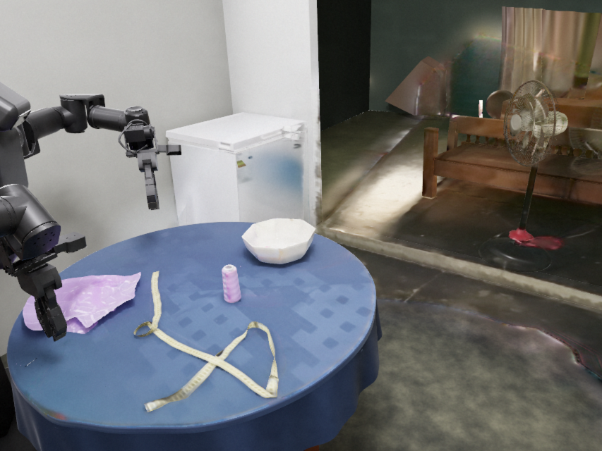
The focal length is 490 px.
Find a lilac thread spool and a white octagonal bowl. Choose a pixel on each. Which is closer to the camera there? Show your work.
Lilac thread spool: pixel (232, 287), depth ≈ 136.4 cm
White octagonal bowl: pixel (272, 234), depth ≈ 171.5 cm
Depths: 136.4 < 171.5
Closer: lilac thread spool
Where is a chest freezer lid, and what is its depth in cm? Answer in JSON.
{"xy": [241, 124], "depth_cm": 299.2}
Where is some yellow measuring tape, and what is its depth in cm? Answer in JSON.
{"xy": [203, 373], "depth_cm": 112.8}
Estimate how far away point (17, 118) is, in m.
1.18
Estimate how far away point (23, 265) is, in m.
1.08
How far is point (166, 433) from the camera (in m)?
1.00
